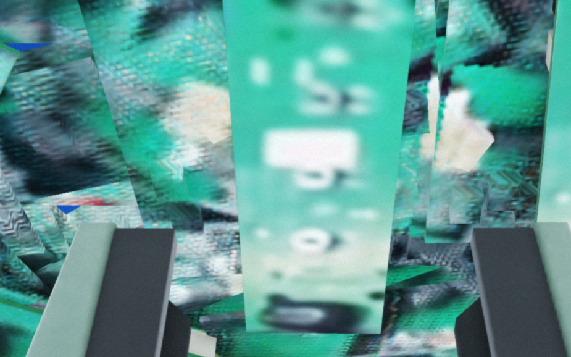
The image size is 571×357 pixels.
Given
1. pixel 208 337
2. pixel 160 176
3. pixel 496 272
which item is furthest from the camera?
pixel 208 337

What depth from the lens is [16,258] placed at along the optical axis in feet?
0.540

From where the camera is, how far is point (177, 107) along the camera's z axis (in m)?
0.137

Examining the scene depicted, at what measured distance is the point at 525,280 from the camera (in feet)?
0.327

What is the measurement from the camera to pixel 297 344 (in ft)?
0.591

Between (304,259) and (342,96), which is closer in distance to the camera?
(342,96)

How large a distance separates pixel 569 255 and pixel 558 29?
0.033m

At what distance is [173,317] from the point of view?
0.382ft

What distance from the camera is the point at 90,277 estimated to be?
0.330ft

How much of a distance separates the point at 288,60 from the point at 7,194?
0.215ft

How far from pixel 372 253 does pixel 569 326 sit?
0.056 metres

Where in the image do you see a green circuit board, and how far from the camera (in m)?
[328, 8], 0.115 m

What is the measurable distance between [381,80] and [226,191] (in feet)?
0.131

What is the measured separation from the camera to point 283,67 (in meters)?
0.121

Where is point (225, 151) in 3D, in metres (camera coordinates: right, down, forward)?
(-0.010, -0.005, 0.143)

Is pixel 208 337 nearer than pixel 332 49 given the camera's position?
No

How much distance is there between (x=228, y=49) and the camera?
0.119 m

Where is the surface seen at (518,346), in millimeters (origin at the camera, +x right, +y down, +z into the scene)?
(26, 19, 93)
